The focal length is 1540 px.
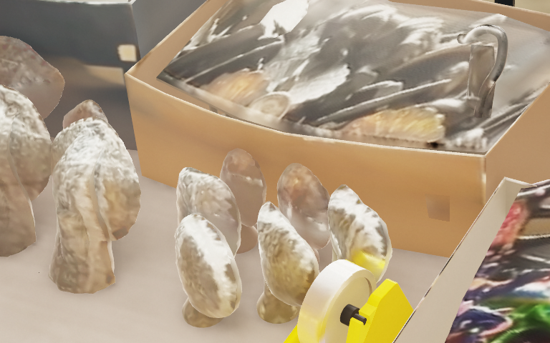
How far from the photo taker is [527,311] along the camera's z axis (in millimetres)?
1319

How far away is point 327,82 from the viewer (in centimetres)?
152.1

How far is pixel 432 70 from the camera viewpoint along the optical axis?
4.983 feet

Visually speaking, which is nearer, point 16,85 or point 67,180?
point 67,180

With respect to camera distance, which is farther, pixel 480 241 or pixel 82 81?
pixel 82 81

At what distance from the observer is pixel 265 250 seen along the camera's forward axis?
1.408m

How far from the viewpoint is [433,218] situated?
1.466 meters

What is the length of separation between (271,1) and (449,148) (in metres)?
0.297

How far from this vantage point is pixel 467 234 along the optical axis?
137.4 cm

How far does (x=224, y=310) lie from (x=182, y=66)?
0.288 metres

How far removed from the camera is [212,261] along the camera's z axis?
1396 mm

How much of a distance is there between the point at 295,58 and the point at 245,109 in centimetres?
8.1

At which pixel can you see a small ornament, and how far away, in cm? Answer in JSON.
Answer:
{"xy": [287, 261], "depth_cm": 138.5}

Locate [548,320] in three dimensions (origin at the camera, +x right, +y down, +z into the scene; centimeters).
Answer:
(23.2, 12.7, 131.0)

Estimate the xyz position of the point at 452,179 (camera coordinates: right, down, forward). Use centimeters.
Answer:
(16.4, 0.7, 142.5)

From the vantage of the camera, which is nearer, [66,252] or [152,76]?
[66,252]

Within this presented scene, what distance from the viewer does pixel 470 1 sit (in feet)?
5.228

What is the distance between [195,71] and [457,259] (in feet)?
1.181
